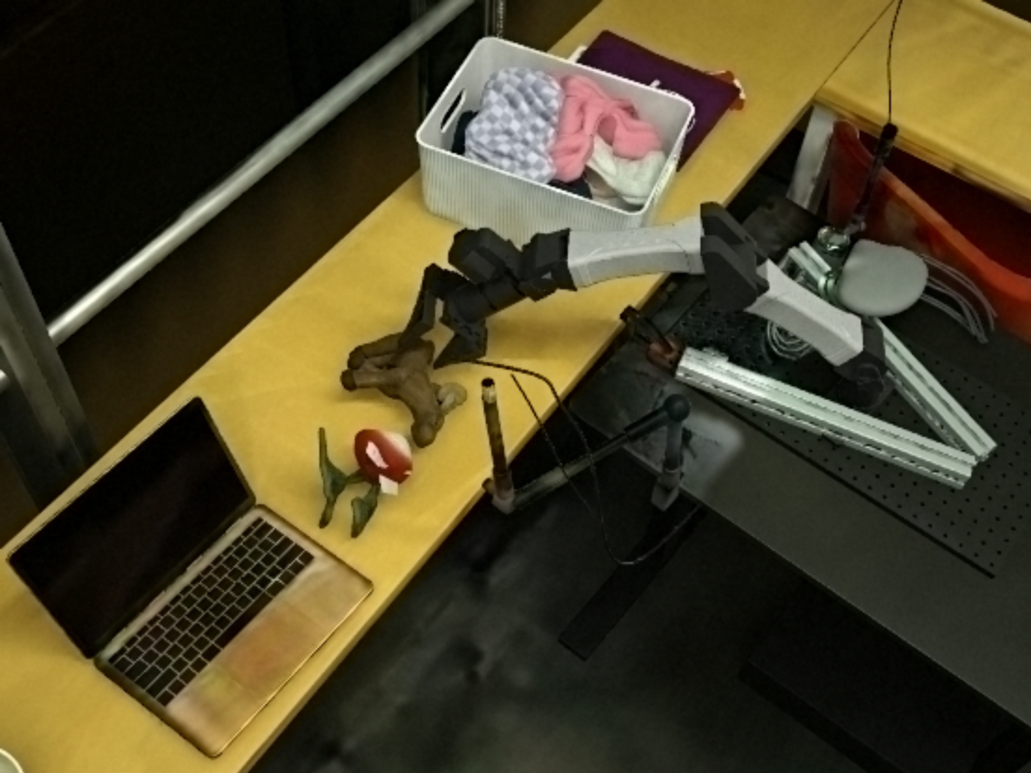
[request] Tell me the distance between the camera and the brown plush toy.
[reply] 1.76 m
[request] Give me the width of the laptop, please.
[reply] 0.35 m
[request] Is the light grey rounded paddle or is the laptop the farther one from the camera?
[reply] The light grey rounded paddle
